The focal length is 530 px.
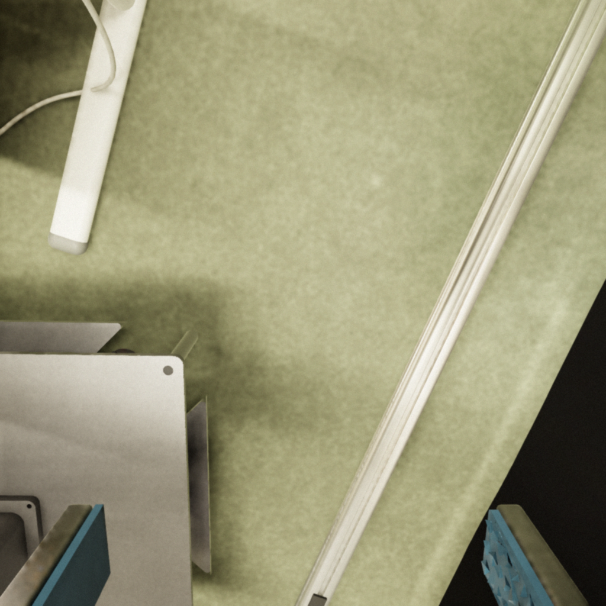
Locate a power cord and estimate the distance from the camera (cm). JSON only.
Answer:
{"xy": [113, 62], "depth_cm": 71.9}

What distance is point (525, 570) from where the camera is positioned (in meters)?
0.110

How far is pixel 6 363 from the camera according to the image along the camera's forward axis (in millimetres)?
663

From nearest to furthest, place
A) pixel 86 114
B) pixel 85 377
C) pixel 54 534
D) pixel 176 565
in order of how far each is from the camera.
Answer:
pixel 54 534, pixel 85 377, pixel 176 565, pixel 86 114

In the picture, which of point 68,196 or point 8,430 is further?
point 68,196

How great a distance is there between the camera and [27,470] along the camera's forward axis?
696 mm

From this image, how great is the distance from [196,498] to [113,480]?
0.213m

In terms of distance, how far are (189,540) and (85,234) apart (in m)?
0.511

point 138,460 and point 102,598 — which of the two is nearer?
point 138,460

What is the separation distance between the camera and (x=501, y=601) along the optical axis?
4.77 inches

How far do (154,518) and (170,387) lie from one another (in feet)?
0.624

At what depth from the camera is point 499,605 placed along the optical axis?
122mm

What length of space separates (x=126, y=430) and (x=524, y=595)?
64.6cm

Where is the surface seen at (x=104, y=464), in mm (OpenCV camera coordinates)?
(-261, 213, 695)

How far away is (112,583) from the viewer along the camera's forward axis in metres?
0.736

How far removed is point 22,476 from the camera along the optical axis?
69.8 cm

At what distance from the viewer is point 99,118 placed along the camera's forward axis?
2.746 ft

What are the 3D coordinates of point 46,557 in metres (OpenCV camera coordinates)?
(-0.055, 0.054, 0.113)
